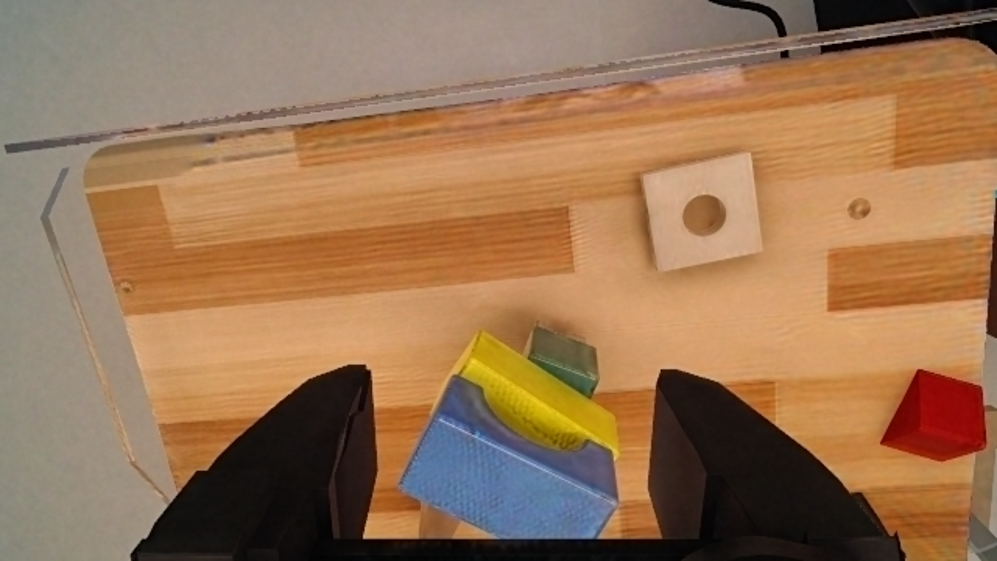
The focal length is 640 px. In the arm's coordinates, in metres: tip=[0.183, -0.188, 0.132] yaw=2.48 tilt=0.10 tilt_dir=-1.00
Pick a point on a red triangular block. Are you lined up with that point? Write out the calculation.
Red triangular block: pixel (937, 426)
Where the gripper would land: (542, 234)
Error right in the image ≈ 0.170 m
Error up in the image ≈ -0.077 m
Image right, in the arm's axes = (cos(yaw), sin(yaw)) = (cos(2.48), sin(2.48)) = (-0.789, 0.614)
Image up, in the arm's axes = (-sin(yaw), cos(yaw)) = (-0.614, -0.789)
Move = error right × image right + error up × image up = 0.170 × (-0.789, 0.614) + (-0.077) × (-0.614, -0.789) = (-0.087, 0.165) m
New position = tip + move = (0.183, -0.188) + (-0.087, 0.165) = (0.096, -0.023) m
Length of the move = √((-0.087)² + 0.165²) = 0.187 m
Lined up (within 0.02 m)? 0.187 ≥ 0.02, so no
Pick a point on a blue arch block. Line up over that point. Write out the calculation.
Blue arch block: pixel (474, 455)
Where the gripper would land: (542, 234)
Error right in the image ≈ -0.015 m
Error up in the image ≈ -0.042 m
Image right, in the arm's axes = (cos(yaw), sin(yaw)) = (cos(2.48), sin(2.48)) = (-0.789, 0.614)
Image up, in the arm's axes = (-sin(yaw), cos(yaw)) = (-0.614, -0.789)
Move = error right × image right + error up × image up = -0.015 × (-0.789, 0.614) + (-0.042) × (-0.614, -0.789) = (0.038, 0.024) m
New position = tip + move = (0.183, -0.188) + (0.038, 0.024) = (0.221, -0.164) m
Length of the move = √(0.038² + 0.024²) = 0.045 m
Lined up before the move (within 0.02 m)? 0.045 ≥ 0.02, so no
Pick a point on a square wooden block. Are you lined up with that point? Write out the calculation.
Square wooden block: pixel (667, 204)
Where the gripper would land: (542, 234)
Error right in the image ≈ 0.052 m
Error up in the image ≈ 0.015 m
Image right, in the arm's axes = (cos(yaw), sin(yaw)) = (cos(2.48), sin(2.48)) = (-0.789, 0.614)
Image up, in the arm's axes = (-sin(yaw), cos(yaw)) = (-0.614, -0.789)
Move = error right × image right + error up × image up = 0.052 × (-0.789, 0.614) + 0.015 × (-0.614, -0.789) = (-0.050, 0.020) m
New position = tip + move = (0.183, -0.188) + (-0.050, 0.020) = (0.133, -0.168) m
Length of the move = √((-0.050)² + 0.020²) = 0.054 m
Lined up (within 0.02 m)? 0.054 ≥ 0.02, so no
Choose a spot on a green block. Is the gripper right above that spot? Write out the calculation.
Green block: pixel (583, 359)
Where the gripper would land: (542, 234)
Error right in the image ≈ 0.019 m
Error up in the image ≈ -0.040 m
Image right, in the arm's axes = (cos(yaw), sin(yaw)) = (cos(2.48), sin(2.48)) = (-0.789, 0.614)
Image up, in the arm's axes = (-sin(yaw), cos(yaw)) = (-0.614, -0.789)
Move = error right × image right + error up × image up = 0.019 × (-0.789, 0.614) + (-0.040) × (-0.614, -0.789) = (0.010, 0.043) m
New position = tip + move = (0.183, -0.188) + (0.010, 0.043) = (0.193, -0.145) m
Length of the move = √(0.010² + 0.043²) = 0.044 m
Lined up (within 0.02 m)? 0.044 ≥ 0.02, so no
